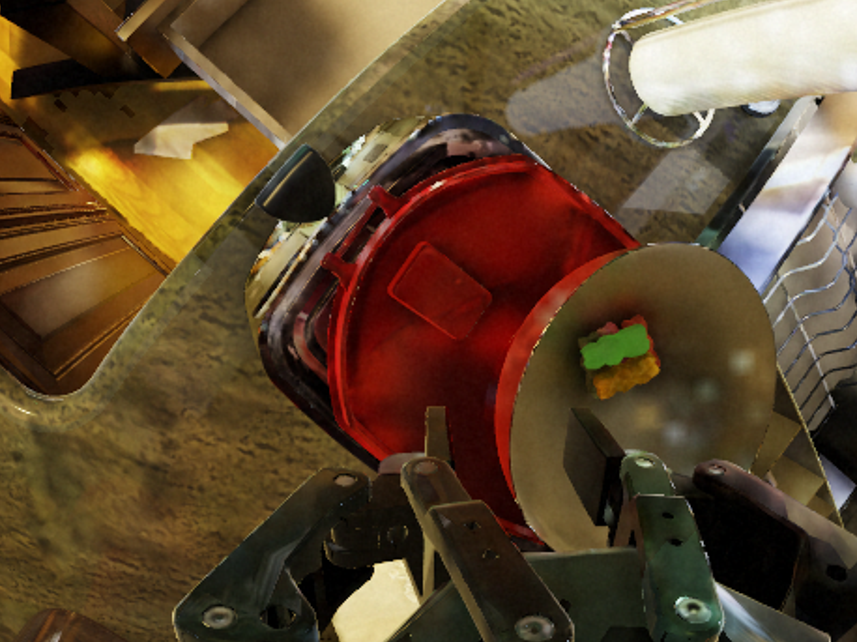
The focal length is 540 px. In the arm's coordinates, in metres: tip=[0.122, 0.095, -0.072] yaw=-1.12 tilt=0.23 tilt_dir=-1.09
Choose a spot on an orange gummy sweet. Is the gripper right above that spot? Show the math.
Orange gummy sweet: pixel (642, 369)
Going straight down, the gripper lands at: (498, 426)
Gap right in the image ≈ 0.073 m
Gap up in the image ≈ 0.007 m
Image right, in the arm's axes = (cos(yaw), sin(yaw)) = (cos(-1.12), sin(-1.12)) = (0.436, -0.900)
Image up, in the arm's axes = (-sin(yaw), cos(yaw)) = (0.900, 0.436)
Move = gap right × image right + gap up × image up = 0.073 × (0.436, -0.900) + 0.007 × (0.900, 0.436) = (0.038, -0.063) m
Goal = tip + move = (0.122, 0.095) + (0.038, -0.063) = (0.160, 0.032) m
Length of the move = √(0.038² + (-0.063)²) = 0.074 m
Lined up (within 0.02 m)? 0.074 ≥ 0.02, so no
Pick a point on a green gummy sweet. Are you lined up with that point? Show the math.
Green gummy sweet: pixel (607, 352)
Going straight down, the gripper lands at: (498, 426)
Gap right in the image ≈ 0.056 m
Gap up in the image ≈ 0.014 m
Image right, in the arm's axes = (cos(yaw), sin(yaw)) = (cos(-1.12), sin(-1.12)) = (0.436, -0.900)
Image up, in the arm's axes = (-sin(yaw), cos(yaw)) = (0.900, 0.436)
Move = gap right × image right + gap up × image up = 0.056 × (0.436, -0.900) + 0.014 × (0.900, 0.436) = (0.037, -0.044) m
Goal = tip + move = (0.122, 0.095) + (0.037, -0.044) = (0.159, 0.051) m
Length of the move = √(0.037² + (-0.044)²) = 0.057 m
Lined up (within 0.02 m)? 0.057 ≥ 0.02, so no
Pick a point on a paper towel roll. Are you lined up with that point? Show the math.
Paper towel roll: pixel (751, 47)
Going straight down, the gripper lands at: (498, 426)
Gap right in the image ≈ 0.208 m
Gap up in the image ≈ 0.186 m
Image right, in the arm's axes = (cos(yaw), sin(yaw)) = (cos(-1.12), sin(-1.12)) = (0.436, -0.900)
Image up, in the arm's axes = (-sin(yaw), cos(yaw)) = (0.900, 0.436)
Move = gap right × image right + gap up × image up = 0.208 × (0.436, -0.900) + 0.186 × (0.900, 0.436) = (0.258, -0.106) m
Goal = tip + move = (0.122, 0.095) + (0.258, -0.106) = (0.380, -0.011) m
Length of the move = √(0.258² + (-0.106)²) = 0.279 m
Lined up (within 0.02 m)? 0.279 ≥ 0.02, so no
